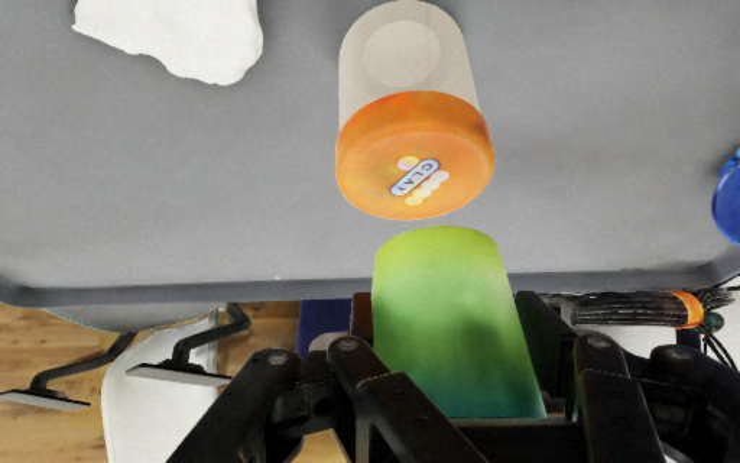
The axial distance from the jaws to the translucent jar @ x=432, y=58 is 46 millimeters.
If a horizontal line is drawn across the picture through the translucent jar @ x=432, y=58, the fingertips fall below it.
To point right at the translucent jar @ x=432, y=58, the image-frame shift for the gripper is up.
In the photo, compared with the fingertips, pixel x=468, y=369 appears lower.
